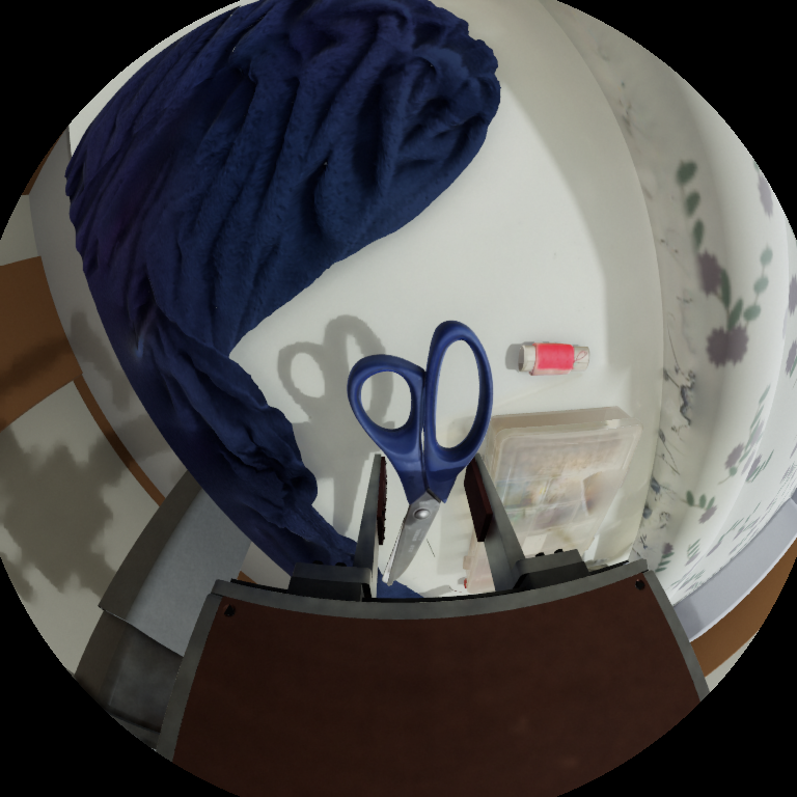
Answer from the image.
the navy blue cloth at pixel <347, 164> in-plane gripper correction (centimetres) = left: 3.9; up: 15.6
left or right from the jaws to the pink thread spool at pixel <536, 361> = right
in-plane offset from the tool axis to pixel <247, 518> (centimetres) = left: 15.7; down: 10.1
